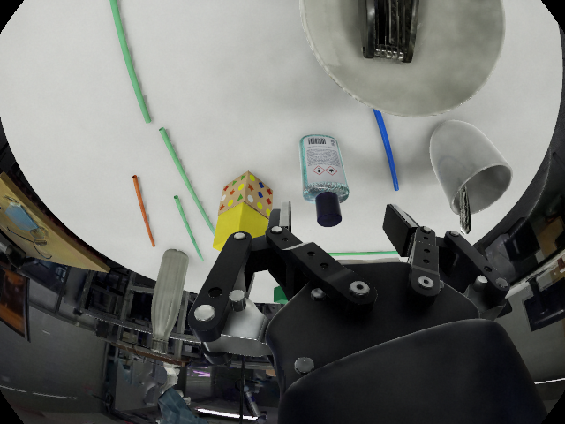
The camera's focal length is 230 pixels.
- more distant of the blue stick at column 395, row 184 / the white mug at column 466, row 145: blue stick
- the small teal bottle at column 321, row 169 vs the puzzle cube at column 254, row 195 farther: puzzle cube
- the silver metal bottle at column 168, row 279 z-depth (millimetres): 463
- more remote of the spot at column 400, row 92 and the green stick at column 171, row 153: green stick at column 171, row 153
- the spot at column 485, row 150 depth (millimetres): 165
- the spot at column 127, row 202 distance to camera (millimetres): 371
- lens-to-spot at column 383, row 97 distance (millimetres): 148
